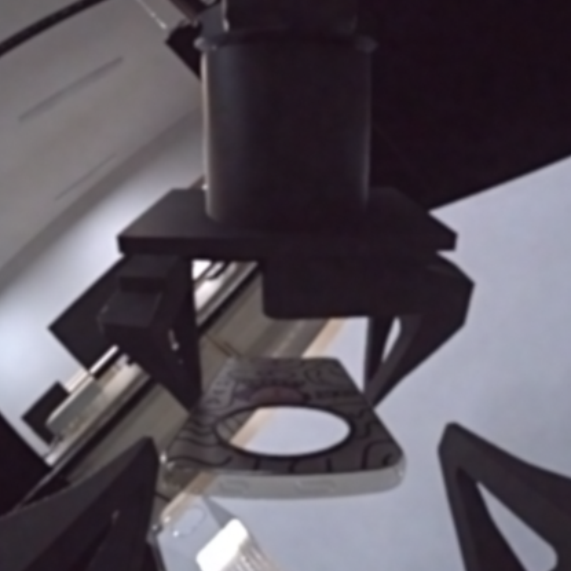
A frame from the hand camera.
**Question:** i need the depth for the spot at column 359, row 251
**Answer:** Approx. 0.104 meters

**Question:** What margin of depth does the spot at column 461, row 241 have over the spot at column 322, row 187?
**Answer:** Approx. 0.452 meters

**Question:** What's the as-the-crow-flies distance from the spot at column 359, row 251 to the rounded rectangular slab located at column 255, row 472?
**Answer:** Approx. 0.074 meters

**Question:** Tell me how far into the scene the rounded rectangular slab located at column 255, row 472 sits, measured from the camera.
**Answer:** Approx. 0.104 meters

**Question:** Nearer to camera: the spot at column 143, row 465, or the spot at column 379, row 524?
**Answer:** The spot at column 143, row 465

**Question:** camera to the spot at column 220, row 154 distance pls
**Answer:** Approx. 0.102 meters

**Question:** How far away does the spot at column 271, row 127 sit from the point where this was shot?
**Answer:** Approx. 0.091 meters

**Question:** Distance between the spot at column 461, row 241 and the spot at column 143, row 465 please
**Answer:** Approx. 0.574 meters

